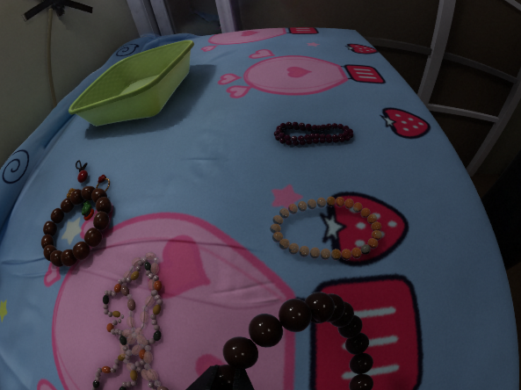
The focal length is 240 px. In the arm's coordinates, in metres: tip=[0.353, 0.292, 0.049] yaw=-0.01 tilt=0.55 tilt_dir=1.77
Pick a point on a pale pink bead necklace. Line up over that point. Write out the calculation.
Pale pink bead necklace: pixel (132, 332)
Spot straight below the gripper: (259, 355)
Offset right in the picture ≈ -0.092 m
Offset up in the picture ≈ 0.008 m
Picture right, in the arm's axes = (cos(yaw), sin(yaw)) = (cos(-0.01), sin(-0.01)) = (1.000, -0.010)
Picture up, in the arm's axes = (-sin(yaw), cos(yaw)) = (0.010, 1.000)
Move = offset right * picture right + offset up * picture up = -0.092 * (1.000, -0.010) + 0.008 * (0.010, 1.000) = (-0.092, 0.009) m
Target = tip + move = (0.353, 0.292) + (-0.092, 0.009) = (0.261, 0.301) m
Length of the move = sqrt((-0.092)^2 + 0.009^2) = 0.092 m
Lined up before moving (within 0.02 m)? 0.092 >= 0.02, so no
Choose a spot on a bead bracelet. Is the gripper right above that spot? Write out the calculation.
Bead bracelet: pixel (358, 251)
Spot straight below the gripper: (259, 355)
Offset right in the picture ≈ 0.070 m
Offset up in the picture ≈ 0.065 m
Picture right, in the arm's axes = (cos(yaw), sin(yaw)) = (cos(-0.01), sin(-0.01)) = (1.000, -0.010)
Picture up, in the arm's axes = (-sin(yaw), cos(yaw)) = (0.010, 1.000)
Move = offset right * picture right + offset up * picture up = 0.070 * (1.000, -0.010) + 0.065 * (0.010, 1.000) = (0.071, 0.064) m
Target = tip + move = (0.353, 0.292) + (0.071, 0.064) = (0.424, 0.356) m
Length of the move = sqrt(0.071^2 + 0.064^2) = 0.096 m
Lined up (within 0.02 m)? 0.096 >= 0.02, so no
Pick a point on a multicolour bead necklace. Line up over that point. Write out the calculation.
Multicolour bead necklace: pixel (147, 263)
Spot straight below the gripper: (259, 355)
Offset right in the picture ≈ -0.088 m
Offset up in the picture ≈ 0.063 m
Picture right, in the arm's axes = (cos(yaw), sin(yaw)) = (cos(-0.01), sin(-0.01)) = (1.000, -0.010)
Picture up, in the arm's axes = (-sin(yaw), cos(yaw)) = (0.010, 1.000)
Move = offset right * picture right + offset up * picture up = -0.088 * (1.000, -0.010) + 0.063 * (0.010, 1.000) = (-0.087, 0.064) m
Target = tip + move = (0.353, 0.292) + (-0.087, 0.064) = (0.266, 0.356) m
Length of the move = sqrt((-0.087)^2 + 0.064^2) = 0.108 m
Lined up before moving (within 0.02 m)? 0.108 >= 0.02, so no
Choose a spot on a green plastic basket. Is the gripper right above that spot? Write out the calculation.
Green plastic basket: pixel (131, 97)
Spot straight below the gripper: (259, 355)
Offset right in the picture ≈ -0.153 m
Offset up in the picture ≈ 0.258 m
Picture right, in the arm's axes = (cos(yaw), sin(yaw)) = (cos(-0.01), sin(-0.01)) = (1.000, -0.010)
Picture up, in the arm's axes = (-sin(yaw), cos(yaw)) = (0.010, 1.000)
Move = offset right * picture right + offset up * picture up = -0.153 * (1.000, -0.010) + 0.258 * (0.010, 1.000) = (-0.150, 0.260) m
Target = tip + move = (0.353, 0.292) + (-0.150, 0.260) = (0.203, 0.552) m
Length of the move = sqrt((-0.150)^2 + 0.260^2) = 0.300 m
Lined up (within 0.02 m)? 0.300 >= 0.02, so no
